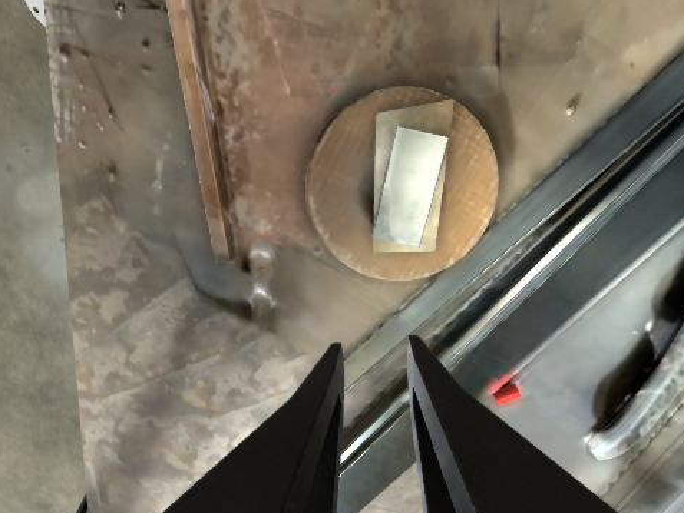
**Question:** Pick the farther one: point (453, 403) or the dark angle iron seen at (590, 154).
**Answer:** The dark angle iron seen at (590, 154).

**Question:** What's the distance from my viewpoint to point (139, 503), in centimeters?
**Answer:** Roughly 43 centimeters.

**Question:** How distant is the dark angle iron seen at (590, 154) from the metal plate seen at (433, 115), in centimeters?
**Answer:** Roughly 12 centimeters.

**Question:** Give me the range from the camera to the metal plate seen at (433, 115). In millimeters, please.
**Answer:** Roughly 257 millimeters.

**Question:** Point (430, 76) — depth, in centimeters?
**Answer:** Roughly 26 centimeters.

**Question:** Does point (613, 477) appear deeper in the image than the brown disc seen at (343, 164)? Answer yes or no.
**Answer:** Yes.

